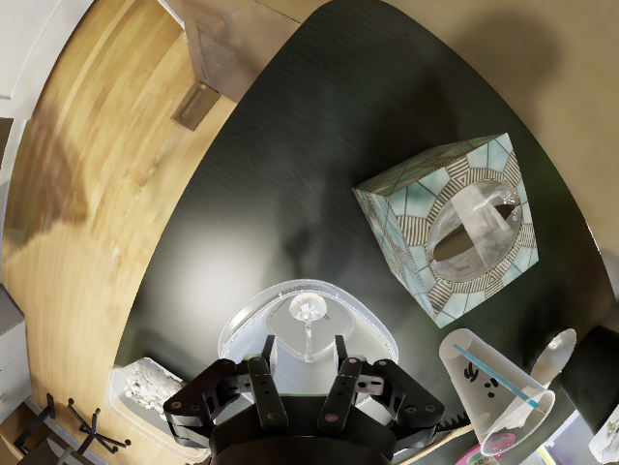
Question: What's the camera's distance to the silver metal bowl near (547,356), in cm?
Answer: The depth is 32.5 centimetres.

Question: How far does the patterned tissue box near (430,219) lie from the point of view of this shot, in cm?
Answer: About 16.2 centimetres from the camera.

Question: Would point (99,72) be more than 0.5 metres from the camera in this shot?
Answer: yes

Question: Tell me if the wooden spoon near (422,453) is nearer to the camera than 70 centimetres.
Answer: yes

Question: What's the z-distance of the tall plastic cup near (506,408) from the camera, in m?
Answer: Estimated at 0.164 metres.

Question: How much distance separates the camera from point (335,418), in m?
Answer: Somewhere near 0.097 metres.

